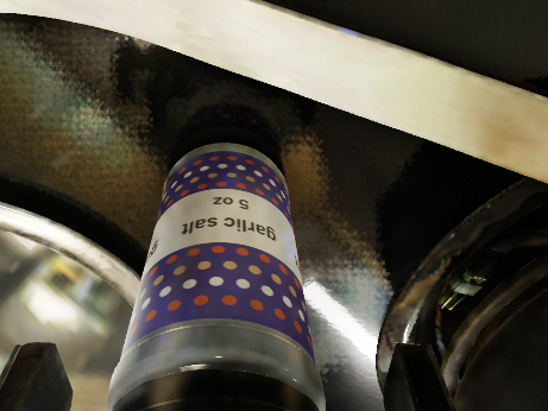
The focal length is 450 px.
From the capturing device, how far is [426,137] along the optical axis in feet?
0.49

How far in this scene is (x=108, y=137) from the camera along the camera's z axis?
15.1 cm

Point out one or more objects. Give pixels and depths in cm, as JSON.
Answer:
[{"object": "slotted wooden spatula", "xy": [165, 5], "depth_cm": 12.1}]

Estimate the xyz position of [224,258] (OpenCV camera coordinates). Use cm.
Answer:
(-1.1, 1.2, 10.2)

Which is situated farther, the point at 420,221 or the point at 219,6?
the point at 420,221

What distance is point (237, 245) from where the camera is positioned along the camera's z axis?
0.11 m

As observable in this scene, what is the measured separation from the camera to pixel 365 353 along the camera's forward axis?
224 mm

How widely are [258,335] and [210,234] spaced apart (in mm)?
32

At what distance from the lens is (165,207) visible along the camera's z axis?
5.19 inches

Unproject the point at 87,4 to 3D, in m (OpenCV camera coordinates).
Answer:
(-0.051, -0.055, 0.120)

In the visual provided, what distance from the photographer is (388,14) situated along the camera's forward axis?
135 mm

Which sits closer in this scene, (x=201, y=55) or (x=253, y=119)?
(x=201, y=55)

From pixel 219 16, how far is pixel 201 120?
1.43 inches

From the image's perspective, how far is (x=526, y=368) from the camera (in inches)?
6.62

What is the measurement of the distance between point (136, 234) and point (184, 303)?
0.300 ft

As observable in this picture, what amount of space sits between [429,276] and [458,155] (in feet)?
0.18

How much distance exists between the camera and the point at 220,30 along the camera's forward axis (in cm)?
12.6
